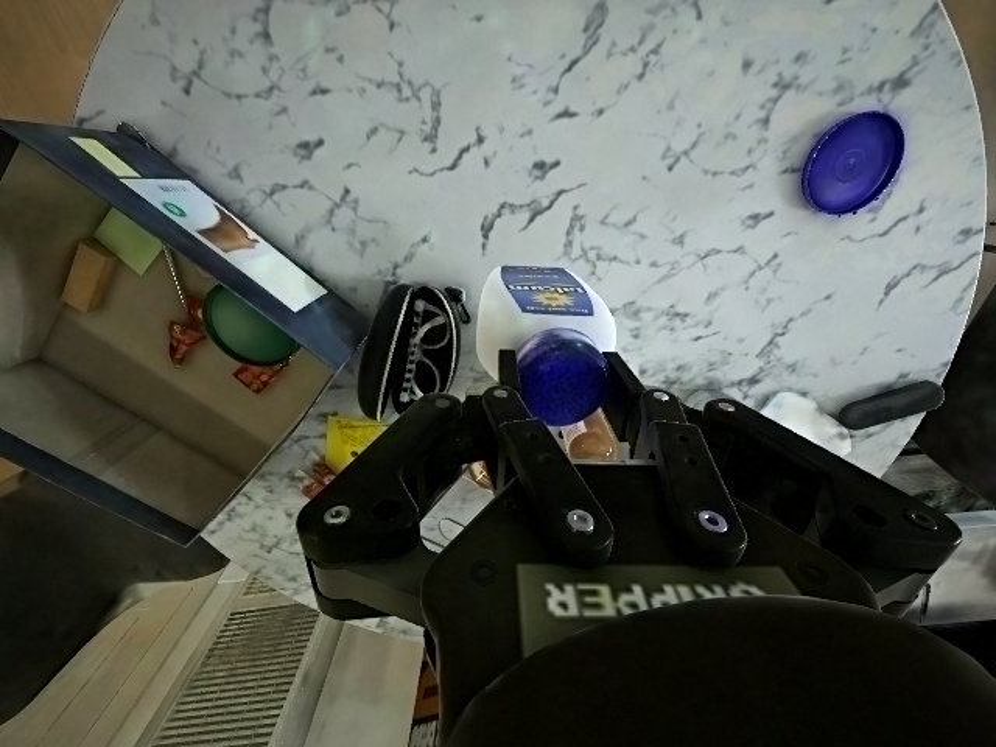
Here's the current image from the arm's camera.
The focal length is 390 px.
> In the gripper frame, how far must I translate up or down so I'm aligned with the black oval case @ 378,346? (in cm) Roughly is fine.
It's 7 cm down.
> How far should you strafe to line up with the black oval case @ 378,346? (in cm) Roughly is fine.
That's 13 cm to the left.
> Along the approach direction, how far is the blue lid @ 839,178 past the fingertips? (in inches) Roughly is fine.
Something like 10 in.
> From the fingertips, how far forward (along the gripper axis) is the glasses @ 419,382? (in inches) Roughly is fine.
Looks like 10 in.
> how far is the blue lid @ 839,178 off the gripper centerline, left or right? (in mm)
Something like 310 mm to the right.
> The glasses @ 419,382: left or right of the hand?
Left, judging by the image.
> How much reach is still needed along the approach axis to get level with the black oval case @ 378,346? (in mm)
The black oval case @ 378,346 is 186 mm ahead.
